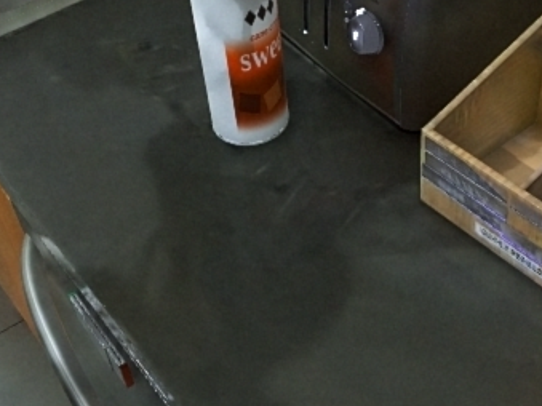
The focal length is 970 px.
(1) how far is it the surface at column 179, row 144 to the surface at column 432, row 179
Measure in centimetres.
Solution: 25.9
(2) depth from camera for the surface at column 432, row 179
Measure in centimetres.
Solution: 82.4
(3) Need depth of the surface at column 179, row 144 from the camera. Measure in centimetres.
Solution: 94.5
(4) How much extra distance from the camera does the surface at column 53, row 183 have compared with the surface at column 438, row 317? Measure in centimetres.
Solution: 15.6
(5) I want to know how far the surface at column 143, row 224 is from the camera. Measure in centimetres.
Solution: 87.3
(6) what depth is the surface at column 453, row 189 at
Measure in centimetres.
Solution: 80.6
